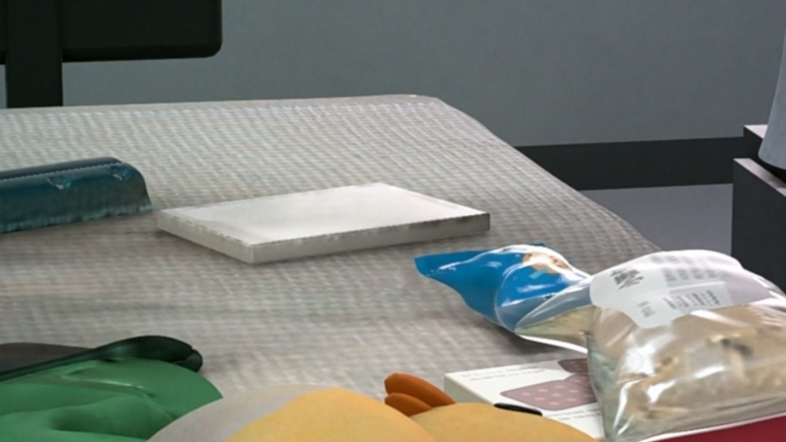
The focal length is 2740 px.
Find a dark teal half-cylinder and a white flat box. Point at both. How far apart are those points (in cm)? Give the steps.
Dark teal half-cylinder: pixel (20, 206), depth ~ 142.7 cm
White flat box: pixel (234, 237), depth ~ 136.6 cm
Gap in the image plane ~ 11.6 cm
Depth gap = 142.7 - 136.6 = 6.1 cm
Total distance = sqrt(gap in the image plane**2 + depth gap**2) = sqrt(11.6**2 + 6.1**2) = 13.1 cm
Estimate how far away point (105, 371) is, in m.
1.094
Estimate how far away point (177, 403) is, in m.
1.059
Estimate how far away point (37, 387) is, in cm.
104.7
